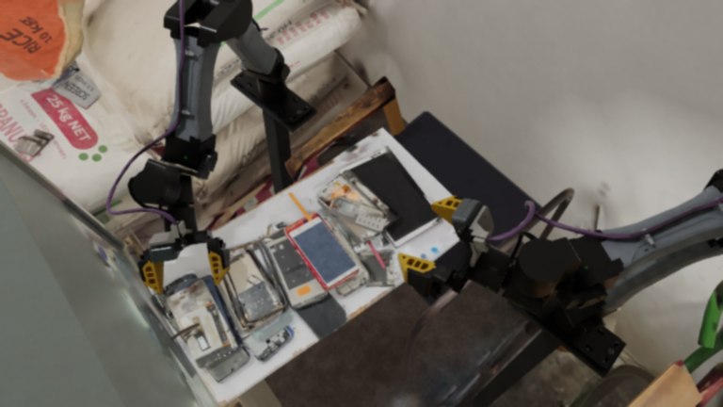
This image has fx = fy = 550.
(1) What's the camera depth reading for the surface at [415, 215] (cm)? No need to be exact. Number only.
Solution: 113
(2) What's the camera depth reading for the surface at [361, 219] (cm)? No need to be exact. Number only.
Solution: 108
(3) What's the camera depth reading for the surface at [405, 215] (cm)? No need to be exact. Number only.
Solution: 113
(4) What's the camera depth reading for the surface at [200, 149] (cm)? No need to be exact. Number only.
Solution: 95
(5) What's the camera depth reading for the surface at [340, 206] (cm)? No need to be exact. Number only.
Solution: 109
